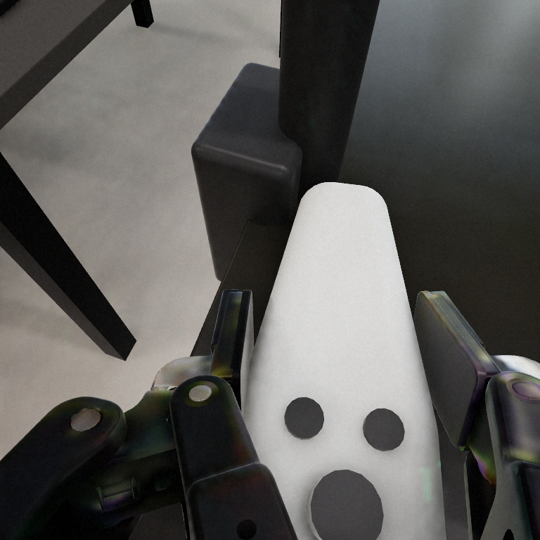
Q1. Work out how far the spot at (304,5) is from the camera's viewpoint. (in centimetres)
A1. 11.0

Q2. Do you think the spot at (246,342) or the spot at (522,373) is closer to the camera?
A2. spot at (522,373)

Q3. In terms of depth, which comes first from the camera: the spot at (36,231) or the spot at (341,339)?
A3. spot at (341,339)

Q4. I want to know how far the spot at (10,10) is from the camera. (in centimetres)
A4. 47.1

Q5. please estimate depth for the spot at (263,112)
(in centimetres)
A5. 15.7

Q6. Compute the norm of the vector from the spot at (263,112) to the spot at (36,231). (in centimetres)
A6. 47.3

